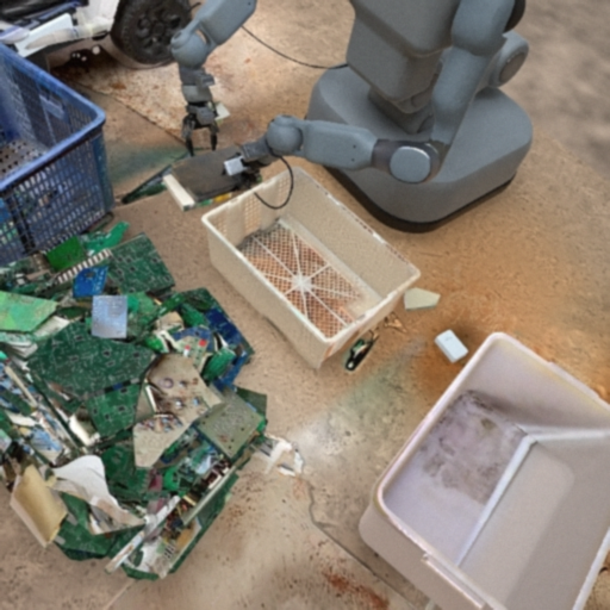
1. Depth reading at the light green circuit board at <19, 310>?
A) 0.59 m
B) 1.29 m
B
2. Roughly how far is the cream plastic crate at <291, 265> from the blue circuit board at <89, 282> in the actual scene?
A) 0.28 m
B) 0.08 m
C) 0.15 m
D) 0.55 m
D
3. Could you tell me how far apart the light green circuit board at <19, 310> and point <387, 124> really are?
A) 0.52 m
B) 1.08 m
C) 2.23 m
B
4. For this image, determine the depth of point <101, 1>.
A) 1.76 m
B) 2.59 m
A
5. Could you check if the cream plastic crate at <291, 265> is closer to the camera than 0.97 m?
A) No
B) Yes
A
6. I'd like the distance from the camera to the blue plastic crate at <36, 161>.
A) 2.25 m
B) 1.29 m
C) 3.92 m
B
